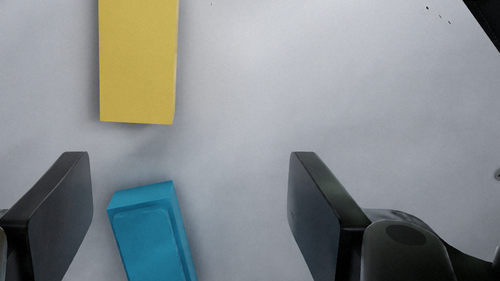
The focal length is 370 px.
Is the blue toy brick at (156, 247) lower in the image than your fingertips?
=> Yes.
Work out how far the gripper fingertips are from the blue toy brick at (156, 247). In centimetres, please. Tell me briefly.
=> Looks like 8 centimetres.
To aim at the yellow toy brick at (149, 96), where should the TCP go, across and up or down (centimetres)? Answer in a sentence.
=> The move is 2 centimetres left and 1 centimetre up.
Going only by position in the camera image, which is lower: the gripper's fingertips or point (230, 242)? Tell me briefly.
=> Point (230, 242) is lower in the camera image.
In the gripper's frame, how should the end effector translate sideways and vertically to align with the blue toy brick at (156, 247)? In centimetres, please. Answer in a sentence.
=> The alignment correction needed for the blue toy brick at (156, 247) in the tool frame is 2 centimetres left and 6 centimetres down.
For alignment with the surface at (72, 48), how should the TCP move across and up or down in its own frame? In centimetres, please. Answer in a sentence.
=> In the gripper frame, pointing the fingers straight at the surface at (72, 48) calls for a shift of 6 centimetres left and 3 centimetres up.
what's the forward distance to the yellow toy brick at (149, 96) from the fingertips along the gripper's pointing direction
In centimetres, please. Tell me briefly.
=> The yellow toy brick at (149, 96): 5 centimetres.
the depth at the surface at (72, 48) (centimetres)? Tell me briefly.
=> 18 centimetres.
